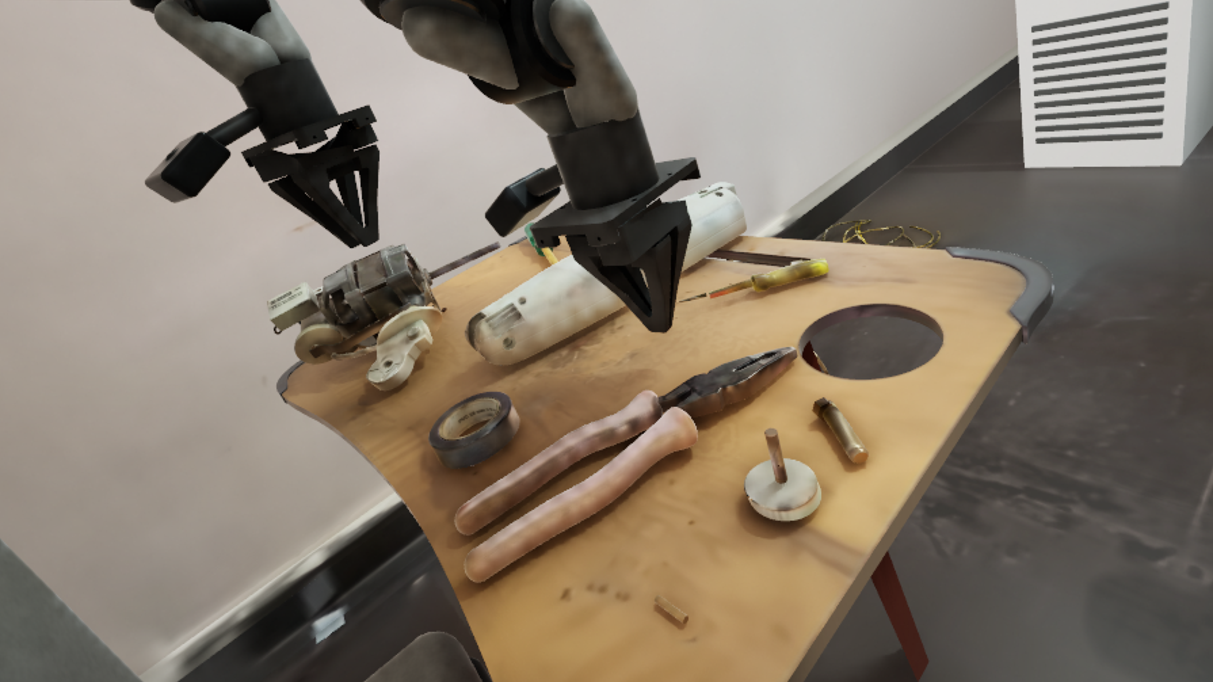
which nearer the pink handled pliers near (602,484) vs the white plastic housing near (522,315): pink handled pliers
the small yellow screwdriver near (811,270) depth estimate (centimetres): 43
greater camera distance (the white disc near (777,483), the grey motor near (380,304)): grey motor
